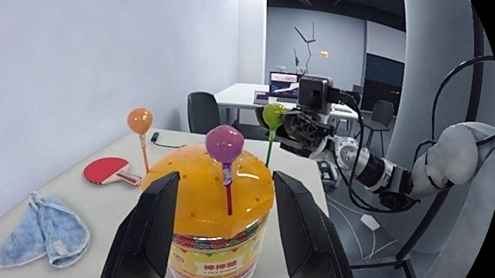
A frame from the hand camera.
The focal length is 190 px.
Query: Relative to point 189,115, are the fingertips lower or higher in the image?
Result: lower
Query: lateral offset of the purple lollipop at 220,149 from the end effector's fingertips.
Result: left 0.003 metres
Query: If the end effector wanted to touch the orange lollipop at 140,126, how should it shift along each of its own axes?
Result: left 0.083 metres, down 0.012 metres, forward 0.081 metres
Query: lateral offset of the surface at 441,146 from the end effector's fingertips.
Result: right 0.264 metres
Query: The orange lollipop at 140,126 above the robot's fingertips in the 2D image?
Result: yes
